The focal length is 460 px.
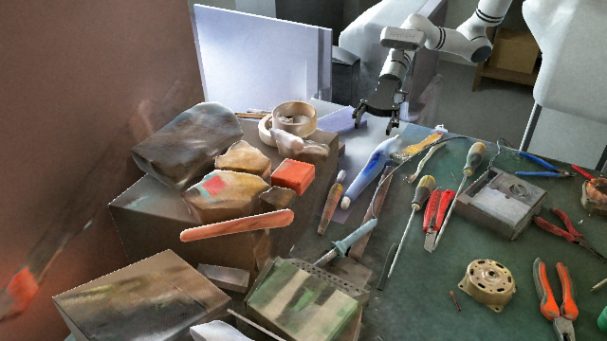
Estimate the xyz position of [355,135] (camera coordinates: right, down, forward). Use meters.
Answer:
(0.136, -0.091, 1.215)

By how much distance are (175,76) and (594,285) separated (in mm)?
859

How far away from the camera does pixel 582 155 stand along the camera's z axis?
128.7cm

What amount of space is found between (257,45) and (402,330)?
1351 millimetres

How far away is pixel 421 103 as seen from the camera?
6.671ft

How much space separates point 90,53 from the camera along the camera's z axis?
70.2cm

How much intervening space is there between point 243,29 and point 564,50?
3.872 ft

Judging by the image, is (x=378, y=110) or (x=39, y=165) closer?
(x=39, y=165)

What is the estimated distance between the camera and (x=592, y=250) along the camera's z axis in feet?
2.90

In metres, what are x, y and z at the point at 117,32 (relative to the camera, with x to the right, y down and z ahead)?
(-0.296, -0.219, 0.735)

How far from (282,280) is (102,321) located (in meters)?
0.27

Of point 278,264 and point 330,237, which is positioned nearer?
point 278,264

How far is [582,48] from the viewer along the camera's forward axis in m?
0.99

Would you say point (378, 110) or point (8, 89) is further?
point (378, 110)

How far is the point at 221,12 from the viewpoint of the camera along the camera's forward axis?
1.82 metres

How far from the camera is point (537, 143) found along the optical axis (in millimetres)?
1348

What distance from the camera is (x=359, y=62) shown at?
6.368ft
